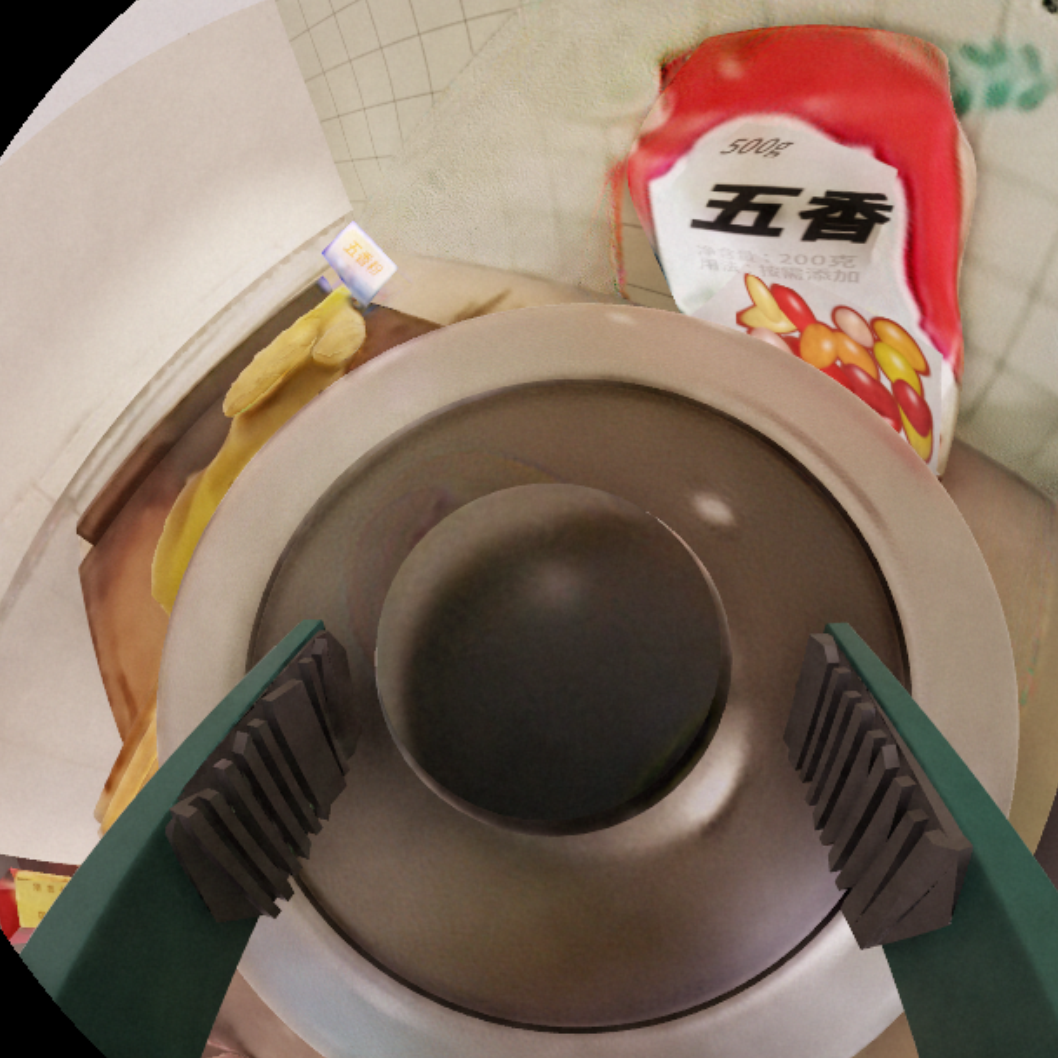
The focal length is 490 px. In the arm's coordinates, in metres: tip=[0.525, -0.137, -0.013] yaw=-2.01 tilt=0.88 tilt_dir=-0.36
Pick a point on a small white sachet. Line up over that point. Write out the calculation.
Small white sachet: at (366, 274)
Where the gripper would land: (579, 707)
Error right in the picture ≈ -0.172 m
Error up in the picture ≈ 0.294 m
Picture right, in the arm's axes = (cos(yaw), sin(yaw)) = (cos(-2.01), sin(-2.01)) = (-0.425, -0.905)
Picture up, in the arm's axes = (-sin(yaw), cos(yaw)) = (0.905, -0.425)
Move = error right * picture right + error up * picture up = -0.172 * (-0.425, -0.905) + 0.294 * (0.905, -0.425) = (0.339, 0.031) m
New position = tip + move = (0.525, -0.137) + (0.339, 0.031) = (0.864, -0.106) m
Length of the move = sqrt(0.339^2 + 0.031^2) = 0.340 m
Lined up already (within 0.02 m)? 0.340 >= 0.02, so no
